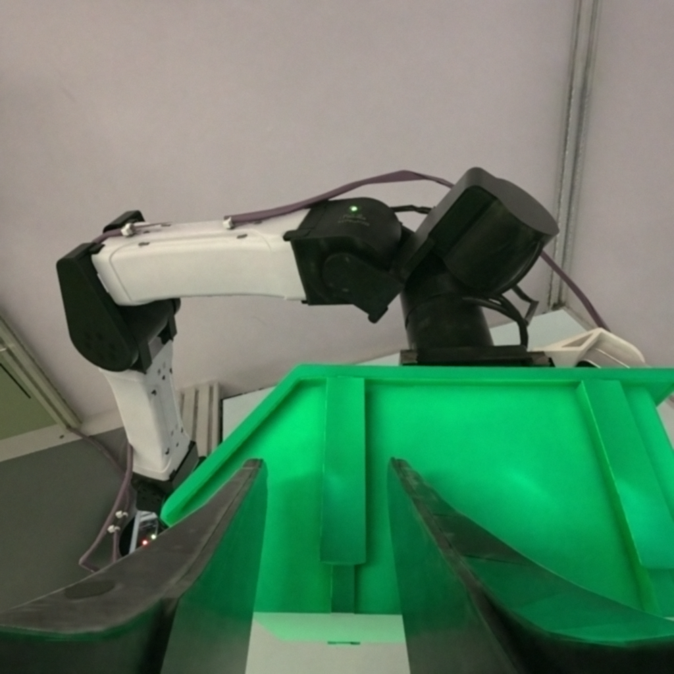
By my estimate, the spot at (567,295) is 38.9 in from the camera.
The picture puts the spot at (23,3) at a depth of 23.6 in.
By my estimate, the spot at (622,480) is 5.7 in from the camera.
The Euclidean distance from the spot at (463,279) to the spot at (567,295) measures 30.7 in.
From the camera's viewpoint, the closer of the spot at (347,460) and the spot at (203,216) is the spot at (347,460).
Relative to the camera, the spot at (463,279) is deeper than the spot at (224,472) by 6.2 in.
